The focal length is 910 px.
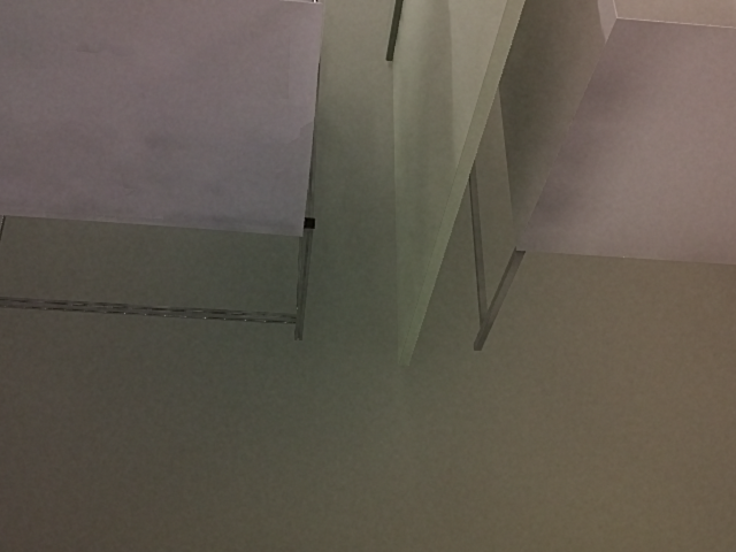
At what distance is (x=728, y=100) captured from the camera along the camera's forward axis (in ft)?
7.96

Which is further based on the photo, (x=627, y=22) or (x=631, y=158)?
(x=631, y=158)

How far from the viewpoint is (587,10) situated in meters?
2.42

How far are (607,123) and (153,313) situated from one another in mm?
1774

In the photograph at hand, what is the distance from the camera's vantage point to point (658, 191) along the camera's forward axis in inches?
108.24

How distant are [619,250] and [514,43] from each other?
2.685ft

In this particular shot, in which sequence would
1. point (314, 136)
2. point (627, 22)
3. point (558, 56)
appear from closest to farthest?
point (627, 22) < point (558, 56) < point (314, 136)

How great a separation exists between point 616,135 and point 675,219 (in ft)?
1.55

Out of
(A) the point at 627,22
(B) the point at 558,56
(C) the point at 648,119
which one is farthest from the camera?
(B) the point at 558,56

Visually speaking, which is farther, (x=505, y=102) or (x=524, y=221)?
(x=505, y=102)

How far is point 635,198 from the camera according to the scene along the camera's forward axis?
9.112ft

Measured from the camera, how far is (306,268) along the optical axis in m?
3.11

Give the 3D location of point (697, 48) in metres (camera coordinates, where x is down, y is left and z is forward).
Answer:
(-0.562, -0.815, 2.276)

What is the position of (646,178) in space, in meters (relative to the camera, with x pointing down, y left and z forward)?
(-0.286, -0.819, 2.699)

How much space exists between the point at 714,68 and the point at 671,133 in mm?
249

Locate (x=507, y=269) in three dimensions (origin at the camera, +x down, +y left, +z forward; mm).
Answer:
(-22, -477, 3131)

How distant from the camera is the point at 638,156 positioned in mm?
2617

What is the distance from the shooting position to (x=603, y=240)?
296.4 centimetres

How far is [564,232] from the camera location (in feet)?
9.60

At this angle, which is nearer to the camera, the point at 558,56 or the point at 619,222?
the point at 558,56

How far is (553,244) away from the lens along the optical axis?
298.0 centimetres

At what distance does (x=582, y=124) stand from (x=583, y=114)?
0.134 feet

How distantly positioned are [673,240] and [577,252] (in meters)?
0.30
